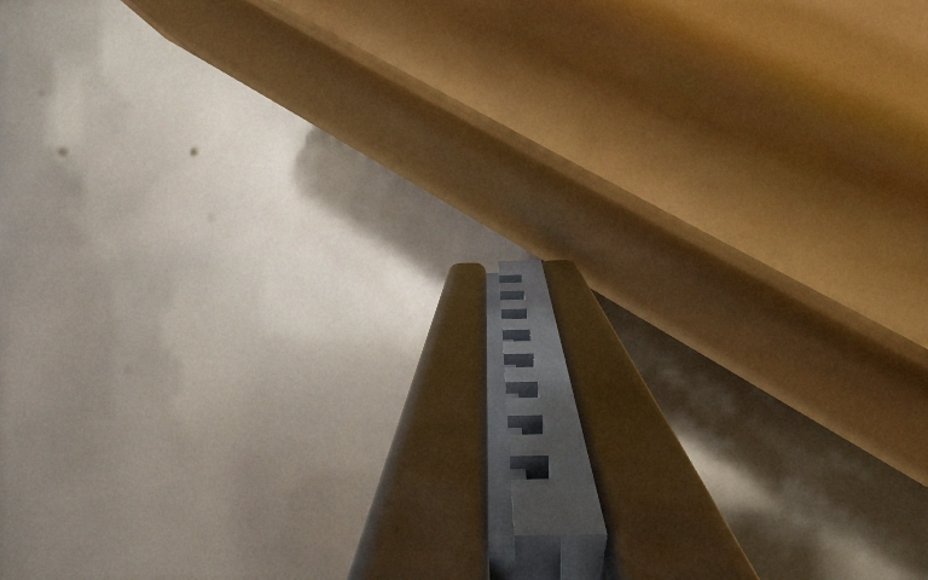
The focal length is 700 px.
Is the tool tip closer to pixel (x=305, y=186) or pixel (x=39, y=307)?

pixel (x=305, y=186)

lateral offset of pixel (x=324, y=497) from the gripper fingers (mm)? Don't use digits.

left thirty-three millimetres

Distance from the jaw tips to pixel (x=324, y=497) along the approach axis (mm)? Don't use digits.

forty-six millimetres

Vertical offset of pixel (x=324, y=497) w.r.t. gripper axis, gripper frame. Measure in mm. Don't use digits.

down fifty millimetres

